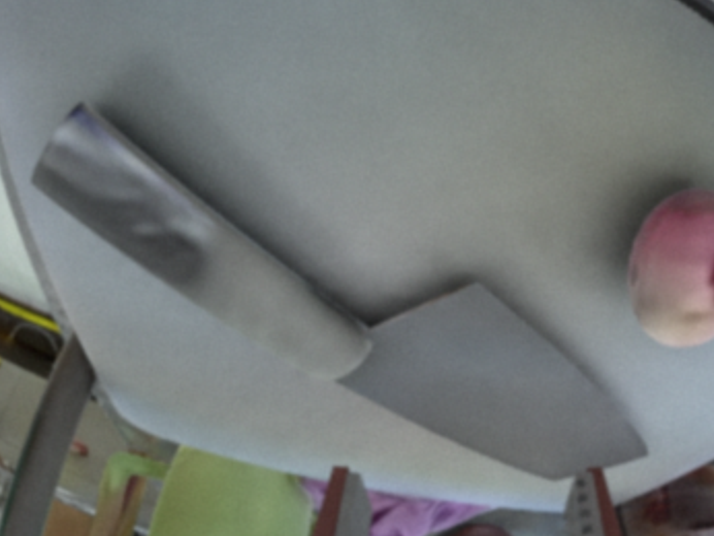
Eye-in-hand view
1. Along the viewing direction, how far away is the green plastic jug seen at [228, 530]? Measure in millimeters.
323 millimeters
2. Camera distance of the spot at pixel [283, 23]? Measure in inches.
3.8 inches
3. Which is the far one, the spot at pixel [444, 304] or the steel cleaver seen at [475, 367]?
the steel cleaver seen at [475, 367]
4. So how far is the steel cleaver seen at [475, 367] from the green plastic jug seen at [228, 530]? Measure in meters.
0.277 meters
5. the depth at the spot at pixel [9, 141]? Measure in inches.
5.2 inches
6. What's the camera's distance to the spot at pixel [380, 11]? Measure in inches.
3.5 inches
